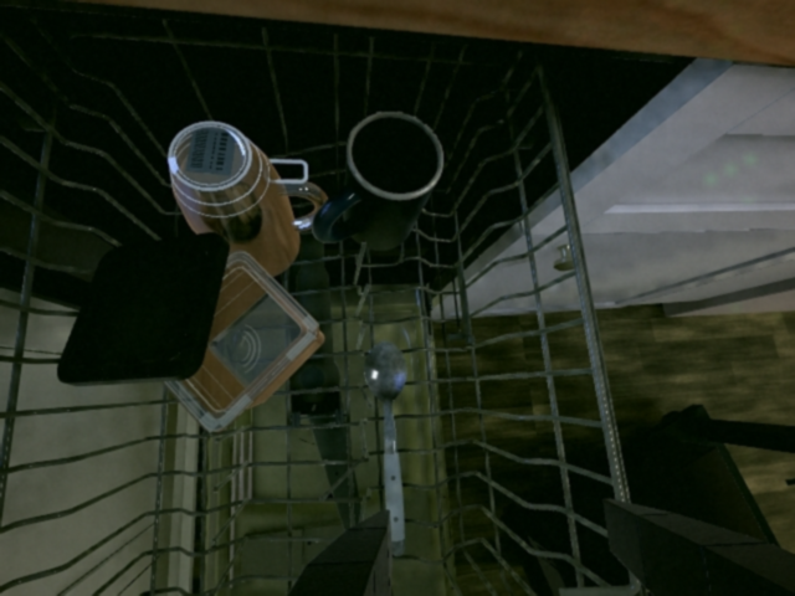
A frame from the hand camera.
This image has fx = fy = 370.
Operator: Check whether the width of the mug near (406, 174) is under 29 millimetres.
Robot: no
Operator: I need to know which is nearer the camera, the glass near (242, 201) or the spoon near (385, 384).
Robot: the glass
Operator: Give me the longest visible dimension of the mug near (406, 174). I need it in millimetres.
Robot: 119 millimetres
